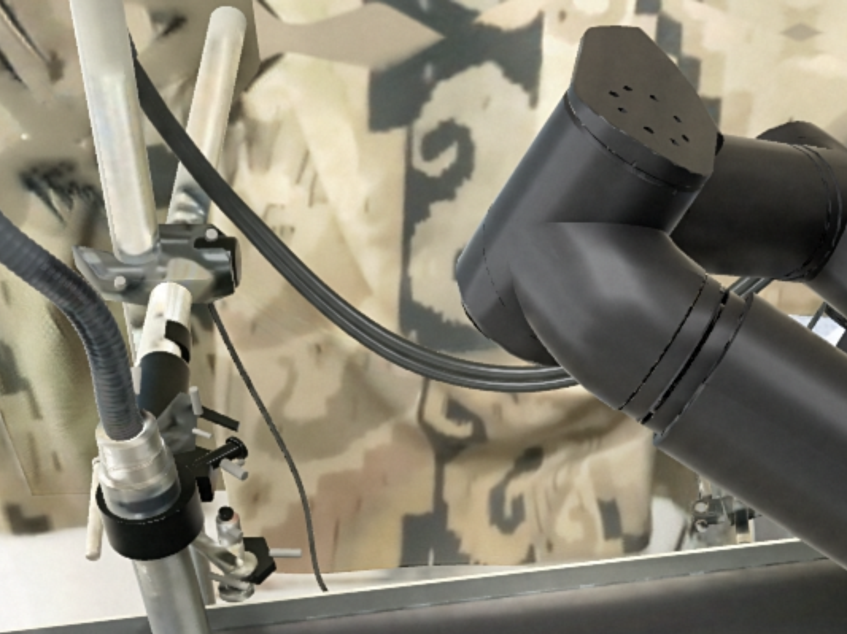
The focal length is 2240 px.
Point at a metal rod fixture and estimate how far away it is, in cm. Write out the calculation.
Pixel: (242, 560)
Edge pixels: (216, 517), (265, 579)
Apparent size = sqrt((265 - 216)^2 + (579 - 517)^2) = 79 px
True size: about 5.4 cm
Depth = focal length * true size / apparent size = 2240 * 5.4 / 79 = 153.1 cm
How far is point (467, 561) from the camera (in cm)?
209.1
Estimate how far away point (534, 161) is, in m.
1.021
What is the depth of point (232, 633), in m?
1.540
